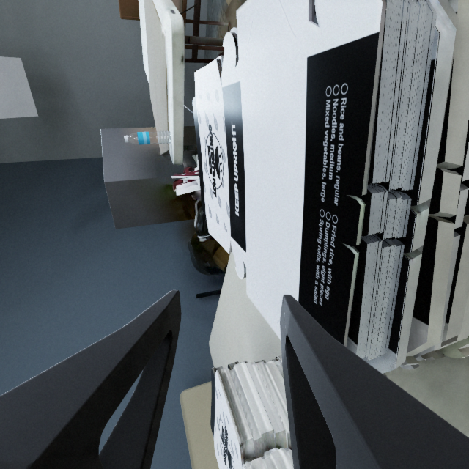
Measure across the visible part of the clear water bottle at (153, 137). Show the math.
Real size ≈ 20.3 cm
Endpoints: (124, 139), (171, 137)
Size in pixels = sqrt((171 - 124)^2 + (139 - 137)^2) = 47 px
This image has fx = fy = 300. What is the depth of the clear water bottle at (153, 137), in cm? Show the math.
Depth = focal length * real size / size in pixels = 300 * 20.3 / 47 = 129.6 cm
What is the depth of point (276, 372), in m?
0.364
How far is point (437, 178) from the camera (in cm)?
15.6
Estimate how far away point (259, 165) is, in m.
0.247
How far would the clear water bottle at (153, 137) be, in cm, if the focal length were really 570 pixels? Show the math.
Depth = focal length * real size / size in pixels = 570 * 20.3 / 47 = 246.2 cm
